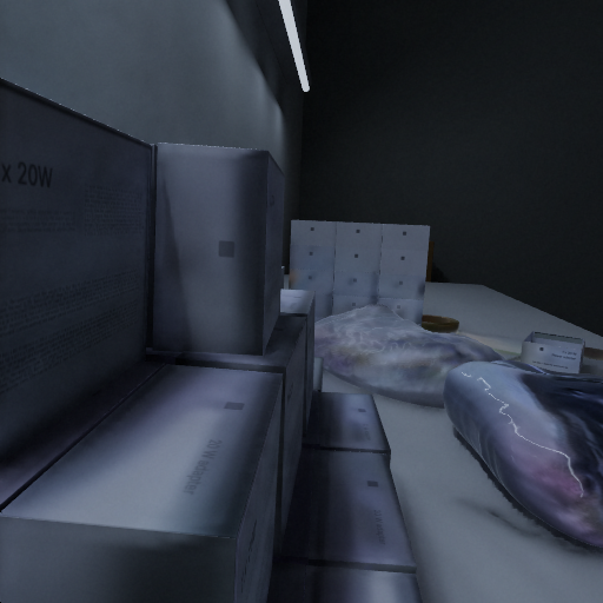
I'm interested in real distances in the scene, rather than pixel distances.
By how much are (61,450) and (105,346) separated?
0.152ft

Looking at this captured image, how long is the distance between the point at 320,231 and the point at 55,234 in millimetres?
758

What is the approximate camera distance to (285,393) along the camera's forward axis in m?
0.188

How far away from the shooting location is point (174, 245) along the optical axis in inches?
7.53

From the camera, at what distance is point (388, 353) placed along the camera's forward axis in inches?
25.63

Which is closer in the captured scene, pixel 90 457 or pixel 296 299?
pixel 90 457

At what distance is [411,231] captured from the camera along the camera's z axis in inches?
33.31

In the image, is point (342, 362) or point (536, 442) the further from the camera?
point (342, 362)

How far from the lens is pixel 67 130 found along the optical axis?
0.396 ft

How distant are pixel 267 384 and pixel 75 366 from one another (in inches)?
2.39

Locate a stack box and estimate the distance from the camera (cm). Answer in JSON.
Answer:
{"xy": [357, 413], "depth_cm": 34.9}

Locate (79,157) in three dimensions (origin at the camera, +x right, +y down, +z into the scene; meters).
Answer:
(-0.058, -0.038, 0.127)

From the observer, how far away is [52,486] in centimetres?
9.7

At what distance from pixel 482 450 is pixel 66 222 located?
0.396 metres

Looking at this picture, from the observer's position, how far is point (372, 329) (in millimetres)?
747

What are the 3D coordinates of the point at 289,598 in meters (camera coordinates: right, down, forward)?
(-0.004, 0.108, 0.176)

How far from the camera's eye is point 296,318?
27.6 centimetres

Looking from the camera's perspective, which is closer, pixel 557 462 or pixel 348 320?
pixel 557 462
